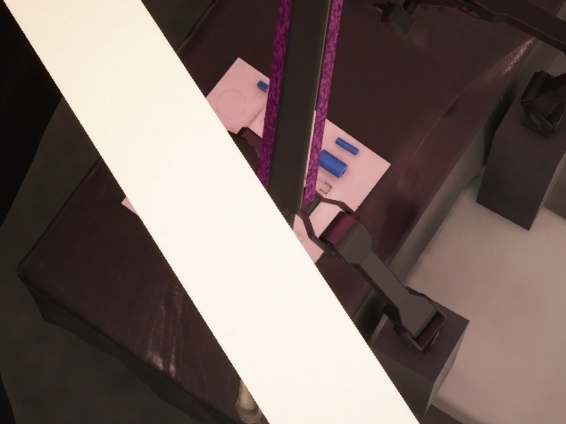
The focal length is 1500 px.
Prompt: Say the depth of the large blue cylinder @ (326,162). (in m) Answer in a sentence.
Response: I'd say 2.96m.

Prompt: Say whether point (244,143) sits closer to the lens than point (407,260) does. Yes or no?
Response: yes

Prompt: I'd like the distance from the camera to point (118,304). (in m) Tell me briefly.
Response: Around 2.94m.

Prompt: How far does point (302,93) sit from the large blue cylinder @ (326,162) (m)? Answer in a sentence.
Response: That's roughly 0.72m.

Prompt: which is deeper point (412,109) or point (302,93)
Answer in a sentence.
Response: It would be point (412,109).

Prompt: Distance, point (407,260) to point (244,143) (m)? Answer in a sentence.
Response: The distance is about 0.58m.

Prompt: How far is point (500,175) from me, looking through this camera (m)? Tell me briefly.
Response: 3.22m, roughly.

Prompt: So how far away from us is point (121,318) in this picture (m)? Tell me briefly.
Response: Maybe 2.93m.

